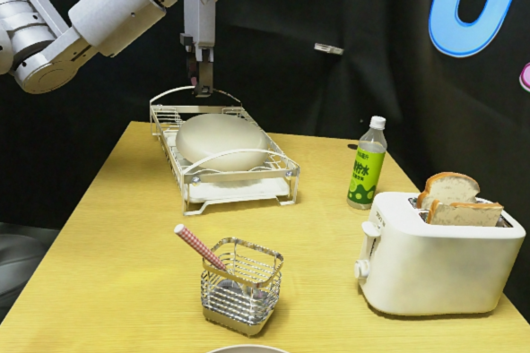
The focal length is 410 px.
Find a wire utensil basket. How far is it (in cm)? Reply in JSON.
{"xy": [225, 312], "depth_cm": 56.8}
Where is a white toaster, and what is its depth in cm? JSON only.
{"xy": [446, 264], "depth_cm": 60.8}
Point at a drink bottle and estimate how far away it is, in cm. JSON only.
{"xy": [368, 171], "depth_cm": 90.3}
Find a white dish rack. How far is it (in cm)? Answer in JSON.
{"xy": [244, 176], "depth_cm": 84.6}
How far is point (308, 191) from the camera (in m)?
1.00
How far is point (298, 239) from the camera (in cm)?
81.2
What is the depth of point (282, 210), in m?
0.90
